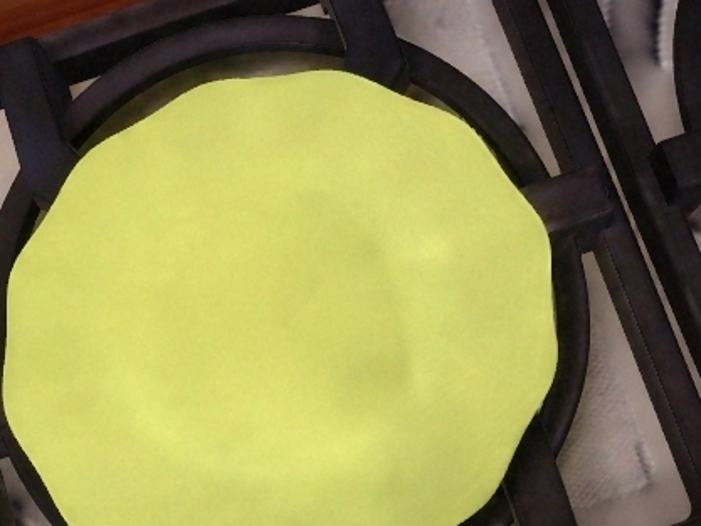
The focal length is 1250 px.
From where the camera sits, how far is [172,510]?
0.21 meters

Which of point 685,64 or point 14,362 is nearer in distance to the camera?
point 14,362

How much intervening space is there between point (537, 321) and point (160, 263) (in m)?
0.07

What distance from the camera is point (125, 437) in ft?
0.71

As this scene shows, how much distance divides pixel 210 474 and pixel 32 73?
0.277 ft

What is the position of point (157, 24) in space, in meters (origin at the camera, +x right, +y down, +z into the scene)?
(-0.038, -0.047, 0.252)

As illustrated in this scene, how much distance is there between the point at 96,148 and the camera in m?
0.23

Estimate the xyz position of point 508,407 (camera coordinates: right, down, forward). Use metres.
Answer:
(0.027, 0.025, 0.211)

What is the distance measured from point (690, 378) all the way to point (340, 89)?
0.08 meters

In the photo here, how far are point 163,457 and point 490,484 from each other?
56mm

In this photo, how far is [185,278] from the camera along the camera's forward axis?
0.23 meters

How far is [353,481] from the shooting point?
0.696 ft

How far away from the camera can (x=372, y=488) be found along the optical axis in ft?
0.69

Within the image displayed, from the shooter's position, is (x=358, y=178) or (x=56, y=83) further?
(x=56, y=83)

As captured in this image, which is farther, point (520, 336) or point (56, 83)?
point (56, 83)

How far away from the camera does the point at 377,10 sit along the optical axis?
24.0cm

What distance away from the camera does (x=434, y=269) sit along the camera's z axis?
223 mm
